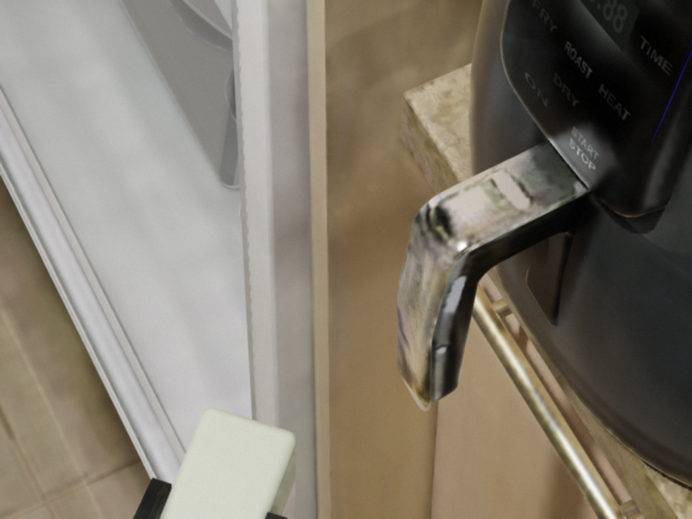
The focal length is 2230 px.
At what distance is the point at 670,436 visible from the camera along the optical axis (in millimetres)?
949

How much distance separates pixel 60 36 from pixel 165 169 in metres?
0.177

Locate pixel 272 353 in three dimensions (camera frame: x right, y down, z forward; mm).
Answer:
(-44, 56, 1331)

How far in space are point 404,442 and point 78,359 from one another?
0.613 metres

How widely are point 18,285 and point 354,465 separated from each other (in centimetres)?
67.8

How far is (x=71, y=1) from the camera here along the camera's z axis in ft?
6.717

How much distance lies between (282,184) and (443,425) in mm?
309

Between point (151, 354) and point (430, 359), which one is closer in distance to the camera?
point (430, 359)

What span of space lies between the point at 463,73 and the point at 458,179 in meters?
0.063

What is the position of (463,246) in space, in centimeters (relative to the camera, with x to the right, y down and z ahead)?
(4.6, -0.5, 86.7)

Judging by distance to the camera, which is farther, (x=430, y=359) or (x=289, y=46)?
(x=289, y=46)

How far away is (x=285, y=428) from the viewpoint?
1416 mm

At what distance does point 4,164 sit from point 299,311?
781 mm

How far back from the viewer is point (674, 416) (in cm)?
93.3

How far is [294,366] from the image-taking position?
53.29 inches

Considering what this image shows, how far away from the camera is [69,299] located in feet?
6.387

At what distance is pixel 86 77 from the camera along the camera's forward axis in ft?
6.568

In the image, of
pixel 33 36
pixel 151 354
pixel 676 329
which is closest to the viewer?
pixel 676 329

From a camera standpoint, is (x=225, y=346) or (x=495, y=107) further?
(x=225, y=346)

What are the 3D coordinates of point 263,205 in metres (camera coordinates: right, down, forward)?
(-0.045, -0.029, 1.202)

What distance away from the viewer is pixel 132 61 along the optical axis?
2012 mm

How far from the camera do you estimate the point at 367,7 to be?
1.033 meters

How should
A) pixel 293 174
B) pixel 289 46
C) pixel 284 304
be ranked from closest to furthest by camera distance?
1. pixel 289 46
2. pixel 293 174
3. pixel 284 304
